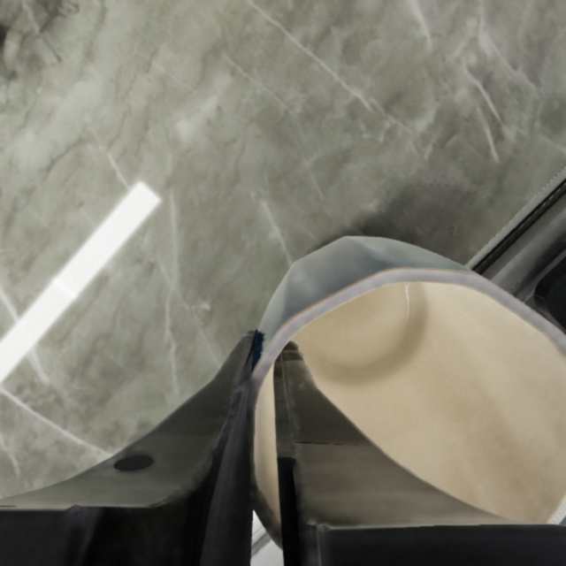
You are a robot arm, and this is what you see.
<question>How far off is point 442,441 from whoever took this picture?</question>
<answer>About 16.5 centimetres from the camera.</answer>
<question>How far off is point 294,6 from whoever took this picture?</question>
<answer>About 19.8 centimetres from the camera.</answer>
<question>How far off is point 523,65 from whoever took this picture?</question>
<answer>About 20.3 centimetres from the camera.</answer>
